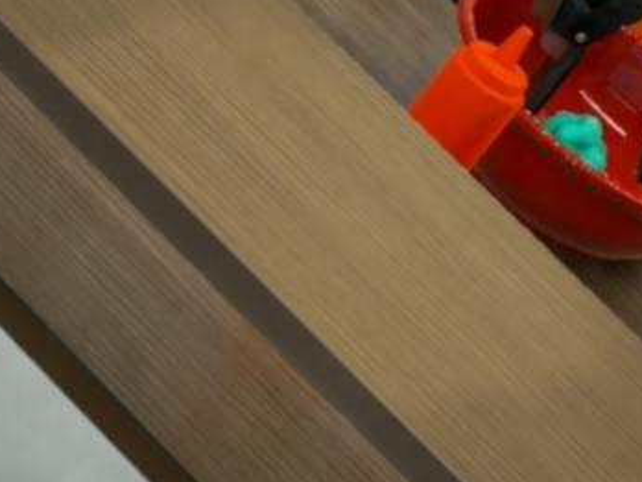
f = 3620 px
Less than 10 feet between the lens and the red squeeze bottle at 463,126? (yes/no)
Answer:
Yes.
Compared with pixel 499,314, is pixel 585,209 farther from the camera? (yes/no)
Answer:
Yes.
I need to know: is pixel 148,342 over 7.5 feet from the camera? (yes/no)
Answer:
No.
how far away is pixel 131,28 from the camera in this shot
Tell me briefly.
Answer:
Its depth is about 4.0 feet.
